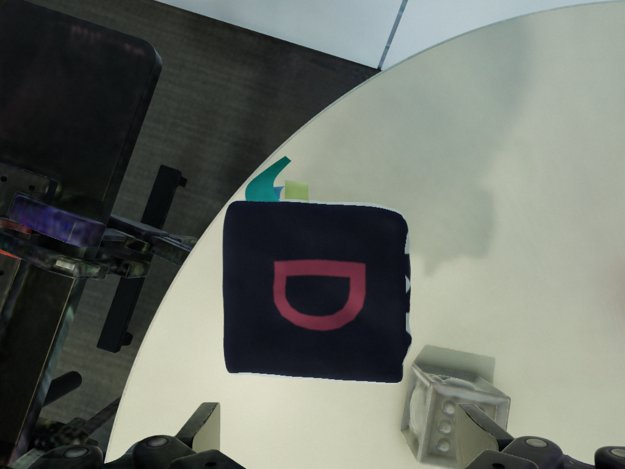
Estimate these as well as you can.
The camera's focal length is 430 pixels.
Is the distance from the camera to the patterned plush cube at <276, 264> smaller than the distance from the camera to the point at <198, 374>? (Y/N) Y.
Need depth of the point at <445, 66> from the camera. Approximately 14.0 in.
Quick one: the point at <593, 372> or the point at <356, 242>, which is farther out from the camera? The point at <593, 372> is the more distant one.
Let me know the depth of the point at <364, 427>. 13.4 in, roughly.
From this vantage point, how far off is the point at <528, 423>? Maybe 13.5 in.
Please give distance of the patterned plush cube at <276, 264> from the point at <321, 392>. Straight line: 7.6 in.
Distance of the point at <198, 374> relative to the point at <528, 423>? Around 10.4 in.
